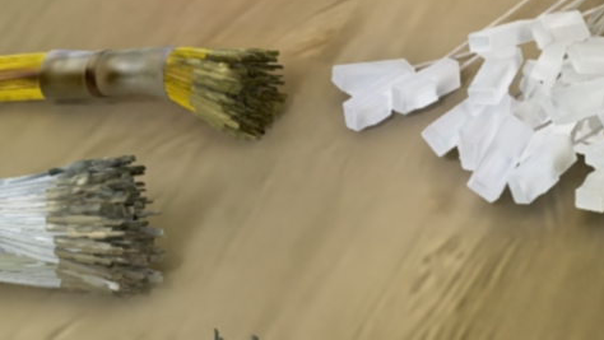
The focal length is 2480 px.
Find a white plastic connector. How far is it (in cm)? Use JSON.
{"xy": [495, 36], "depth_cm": 75.7}
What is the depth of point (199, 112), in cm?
80.3
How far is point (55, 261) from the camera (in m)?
0.716
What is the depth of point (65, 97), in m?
0.832
